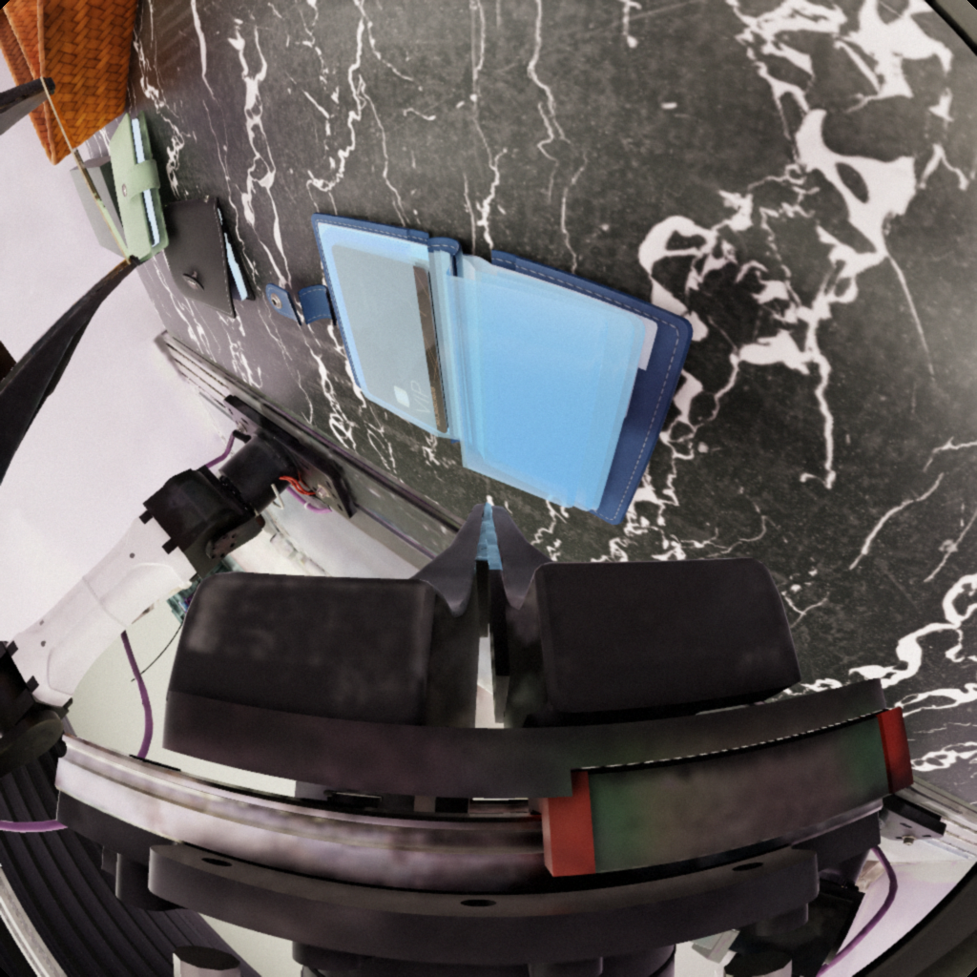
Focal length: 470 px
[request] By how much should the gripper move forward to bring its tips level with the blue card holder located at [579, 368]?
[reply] 2.8 cm
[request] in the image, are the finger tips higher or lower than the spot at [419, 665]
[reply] higher
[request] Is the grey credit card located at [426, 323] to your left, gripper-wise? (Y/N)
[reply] Y
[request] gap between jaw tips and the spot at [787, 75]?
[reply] 13.8 cm
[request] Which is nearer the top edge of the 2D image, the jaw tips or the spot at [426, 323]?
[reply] the spot at [426, 323]
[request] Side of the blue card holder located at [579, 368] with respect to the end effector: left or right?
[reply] right
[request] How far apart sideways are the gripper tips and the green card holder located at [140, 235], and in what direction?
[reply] left: 23.7 cm
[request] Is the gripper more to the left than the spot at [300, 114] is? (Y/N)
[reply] N
